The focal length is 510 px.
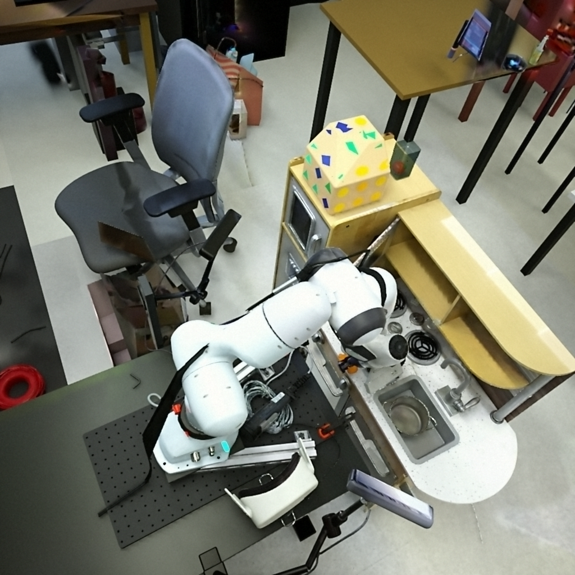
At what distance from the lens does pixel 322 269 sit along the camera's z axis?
1025 mm

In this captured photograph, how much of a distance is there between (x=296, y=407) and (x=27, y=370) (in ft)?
4.186

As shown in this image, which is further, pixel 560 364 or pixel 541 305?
pixel 541 305

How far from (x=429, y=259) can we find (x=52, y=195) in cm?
204.4

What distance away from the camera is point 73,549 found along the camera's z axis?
3.941 ft

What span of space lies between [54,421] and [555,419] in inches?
80.58

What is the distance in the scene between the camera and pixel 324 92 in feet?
8.531

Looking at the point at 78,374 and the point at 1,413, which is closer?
the point at 1,413

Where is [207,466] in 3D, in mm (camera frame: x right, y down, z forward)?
(-201, 450, 1288)

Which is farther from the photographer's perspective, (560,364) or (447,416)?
(447,416)

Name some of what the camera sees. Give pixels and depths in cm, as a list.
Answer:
- chair (188, 139): 200.9 cm
- white vr headset (291, 482): 118.3 cm
- grey cable (266, 392): 142.7 cm
- door (303, 221): 160.8 cm
- patterned block (356, 174): 138.4 cm
- silver pot (405, 417): 168.3 cm

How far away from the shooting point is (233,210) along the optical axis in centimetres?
135.9

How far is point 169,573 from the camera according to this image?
119.4cm

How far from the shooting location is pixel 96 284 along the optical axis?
7.009 feet

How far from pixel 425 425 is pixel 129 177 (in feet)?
5.069

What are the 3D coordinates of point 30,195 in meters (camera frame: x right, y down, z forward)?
(-1.358, -0.487, 2.701)

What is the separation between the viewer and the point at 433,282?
161.7cm

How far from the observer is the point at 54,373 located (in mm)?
2169
